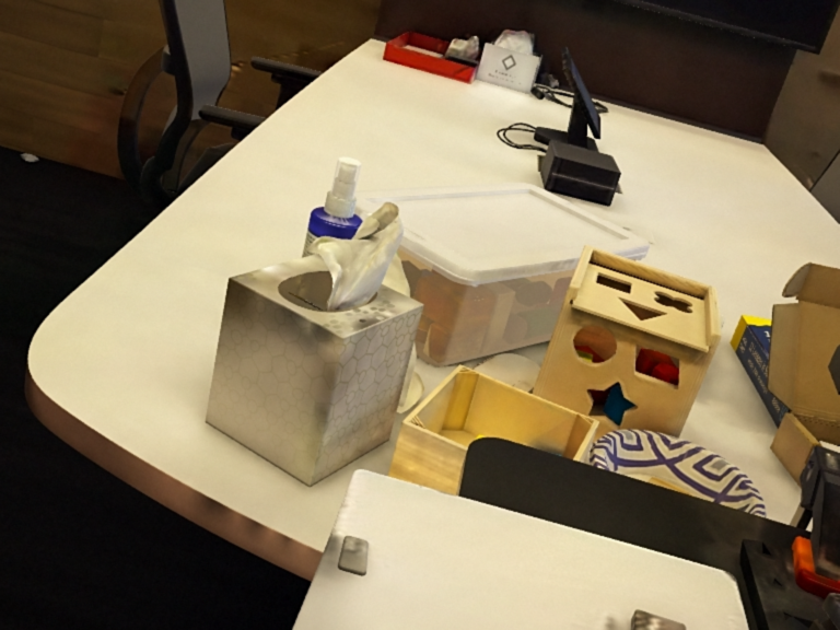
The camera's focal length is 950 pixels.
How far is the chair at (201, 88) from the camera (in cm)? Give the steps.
Physical span ≈ 49.5 cm
Edges: (159, 208), (226, 20)
Apparent span = √((226 - 159)² + (208 - 20)²) = 200 px
Depth = focal length · physical span / apparent span = 950 · 49.5 / 200 = 235.1 cm
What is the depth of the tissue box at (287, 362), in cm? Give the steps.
Physical span ≈ 15.4 cm
Edges: (217, 345), (401, 392)
Apparent span = √((401 - 217)² + (392 - 345)²) = 190 px
Depth = focal length · physical span / apparent span = 950 · 15.4 / 190 = 77.0 cm
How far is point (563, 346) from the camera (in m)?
0.876
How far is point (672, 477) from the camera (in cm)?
86.2
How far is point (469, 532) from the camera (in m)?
0.462
